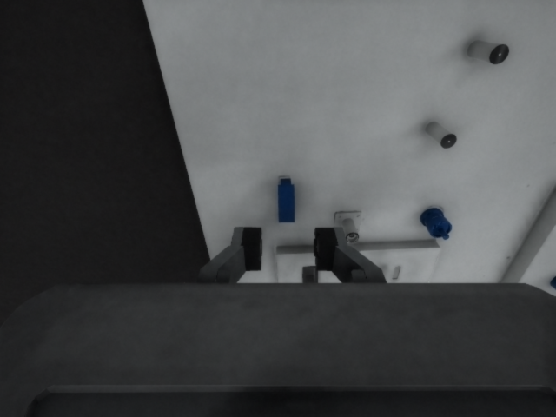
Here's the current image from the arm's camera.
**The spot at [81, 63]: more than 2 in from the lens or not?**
Yes.

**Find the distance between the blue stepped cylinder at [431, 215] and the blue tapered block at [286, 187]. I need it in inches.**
4 in.

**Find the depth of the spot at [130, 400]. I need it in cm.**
8 cm.

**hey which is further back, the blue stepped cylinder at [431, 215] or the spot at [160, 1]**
The blue stepped cylinder at [431, 215].

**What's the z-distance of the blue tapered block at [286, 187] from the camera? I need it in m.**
0.17 m.

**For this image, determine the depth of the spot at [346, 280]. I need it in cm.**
14 cm.

